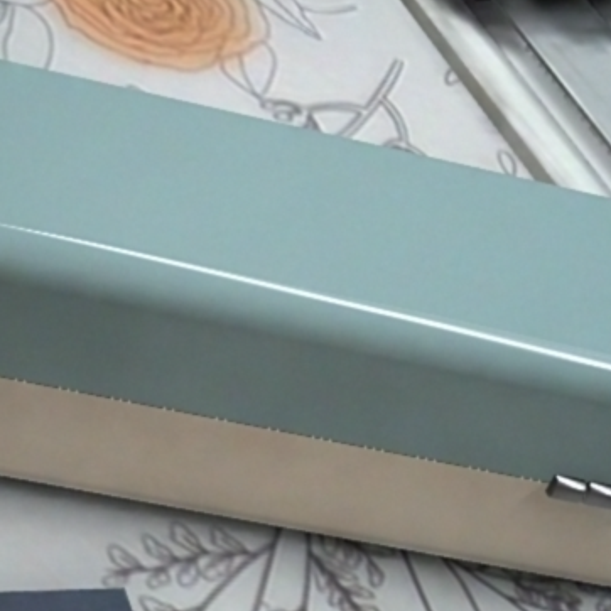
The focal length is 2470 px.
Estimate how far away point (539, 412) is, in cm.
32.8
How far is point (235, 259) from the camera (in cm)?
31.7
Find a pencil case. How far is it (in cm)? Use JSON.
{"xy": [351, 380], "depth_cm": 32.2}
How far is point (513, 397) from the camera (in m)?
0.326
